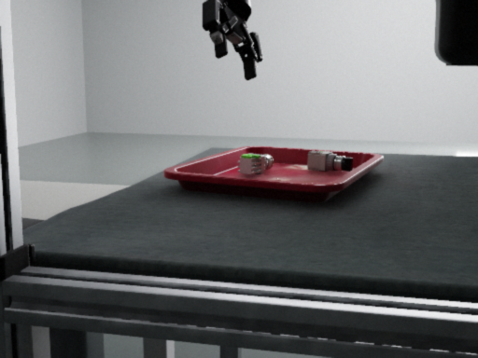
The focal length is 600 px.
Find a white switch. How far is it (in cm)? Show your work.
Pixel: (314, 160)
Edge pixels: (307, 161), (352, 161)
Apparent size = 352 - 307 = 45 px
Real size: about 7.4 cm
Distance from the camera = focal length * real size / apparent size = 600 * 7.4 / 45 = 98.7 cm
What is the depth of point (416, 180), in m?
0.922
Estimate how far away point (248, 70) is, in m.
1.078
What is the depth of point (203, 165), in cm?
91.6
